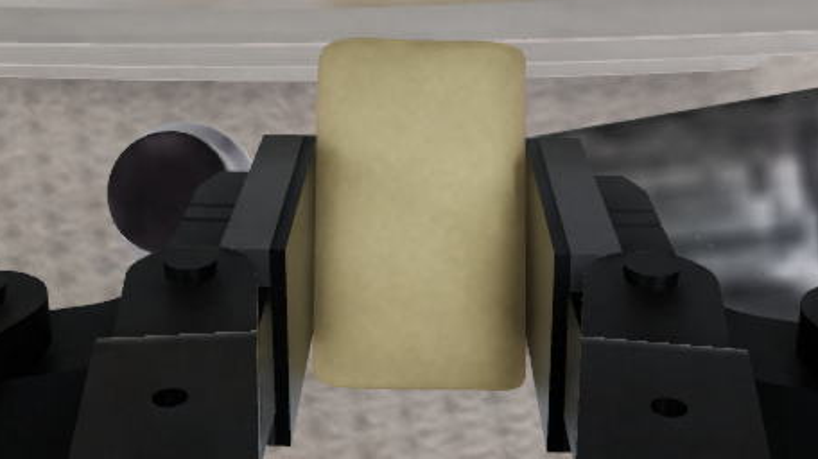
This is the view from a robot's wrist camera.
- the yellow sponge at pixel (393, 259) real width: 2.5 cm
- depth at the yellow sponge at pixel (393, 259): 15.0 cm
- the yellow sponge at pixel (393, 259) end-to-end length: 4.1 cm
